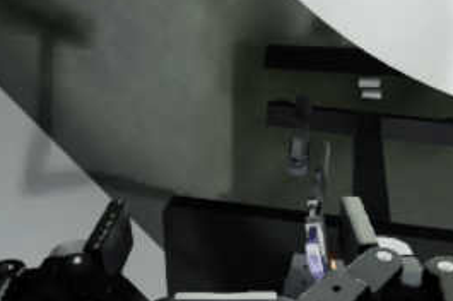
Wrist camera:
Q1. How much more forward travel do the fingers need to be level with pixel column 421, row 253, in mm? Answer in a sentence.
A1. The forward distance from the fingertips along the approach axis to pixel column 421, row 253 is 263 millimetres.

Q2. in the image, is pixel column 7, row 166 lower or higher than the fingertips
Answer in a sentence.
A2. Pixel column 7, row 166 is higher in the image.

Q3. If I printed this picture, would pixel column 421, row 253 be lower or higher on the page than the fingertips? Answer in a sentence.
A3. In the picture, pixel column 421, row 253 appears lower than the fingertips.

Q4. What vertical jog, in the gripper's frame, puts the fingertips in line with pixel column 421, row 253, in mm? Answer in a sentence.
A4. The up/down offset of pixel column 421, row 253 from the tool axis, in the tool frame, is 201 millimetres down.

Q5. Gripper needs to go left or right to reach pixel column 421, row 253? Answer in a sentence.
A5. The side of the gripper that pixel column 421, row 253 is on is the right.

